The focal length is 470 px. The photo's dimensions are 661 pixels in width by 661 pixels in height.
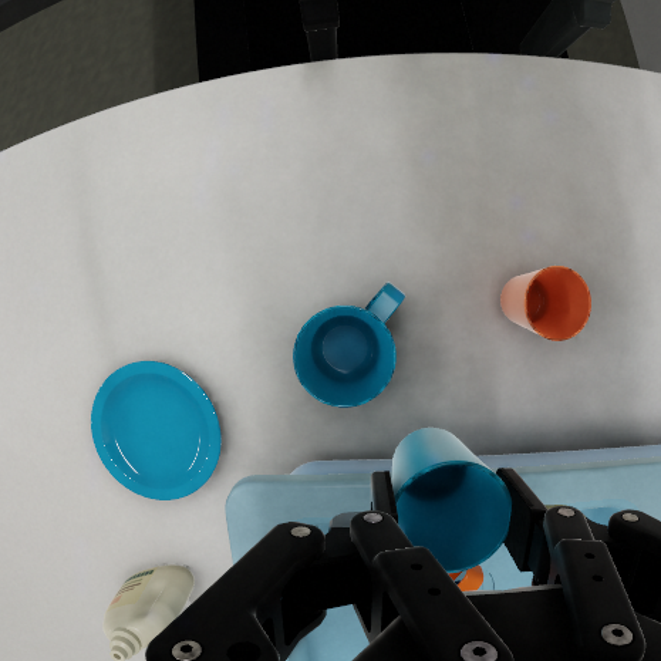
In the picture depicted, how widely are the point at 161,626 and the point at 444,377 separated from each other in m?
0.25

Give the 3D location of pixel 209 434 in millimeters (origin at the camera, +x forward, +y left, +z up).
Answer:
(296, 79, -66)

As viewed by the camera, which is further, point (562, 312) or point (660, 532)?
point (562, 312)

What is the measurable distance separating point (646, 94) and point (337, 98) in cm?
22.9

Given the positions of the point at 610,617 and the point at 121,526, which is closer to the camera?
the point at 610,617

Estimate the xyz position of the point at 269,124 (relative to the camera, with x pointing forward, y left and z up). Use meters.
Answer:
(0.287, 0.041, 0.134)

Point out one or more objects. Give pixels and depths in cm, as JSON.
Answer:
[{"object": "orange cup", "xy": [545, 312], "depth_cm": 28.4}, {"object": "cream bottle", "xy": [161, 594], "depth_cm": 27.5}, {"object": "blue saucer", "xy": [171, 461], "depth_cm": 30.5}, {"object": "blue cup", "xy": [343, 336], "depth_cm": 29.4}]

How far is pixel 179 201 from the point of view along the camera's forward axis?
29.4 centimetres

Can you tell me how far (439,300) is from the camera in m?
0.29

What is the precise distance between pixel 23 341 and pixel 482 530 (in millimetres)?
331

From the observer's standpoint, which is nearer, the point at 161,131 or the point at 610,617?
the point at 610,617

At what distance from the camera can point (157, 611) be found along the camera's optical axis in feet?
0.85

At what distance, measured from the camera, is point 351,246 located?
0.29 metres

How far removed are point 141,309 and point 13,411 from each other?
0.468 ft

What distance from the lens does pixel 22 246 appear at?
30.0cm

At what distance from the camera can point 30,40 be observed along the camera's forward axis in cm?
90.9

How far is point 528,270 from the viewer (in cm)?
28.9

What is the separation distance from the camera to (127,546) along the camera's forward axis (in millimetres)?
318
